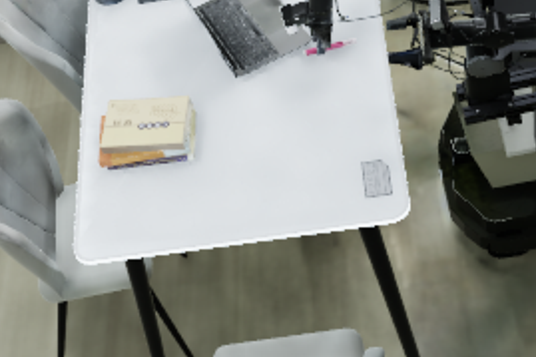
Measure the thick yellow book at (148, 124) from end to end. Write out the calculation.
True size ≈ 21.0 cm
Opposite edges: (103, 127), (188, 122)
Size in pixels = √((188 − 103)² + (127 − 122)²) = 85 px
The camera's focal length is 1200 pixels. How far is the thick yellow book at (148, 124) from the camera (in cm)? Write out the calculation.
Distance = focal length × true size ÷ size in pixels = 1200 × 21.0 ÷ 85 = 296.5 cm
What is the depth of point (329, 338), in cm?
276.9
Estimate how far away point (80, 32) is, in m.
3.509
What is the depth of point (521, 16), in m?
2.544
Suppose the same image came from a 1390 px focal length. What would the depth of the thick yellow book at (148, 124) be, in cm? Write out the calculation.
Distance = focal length × true size ÷ size in pixels = 1390 × 21.0 ÷ 85 = 343.4 cm
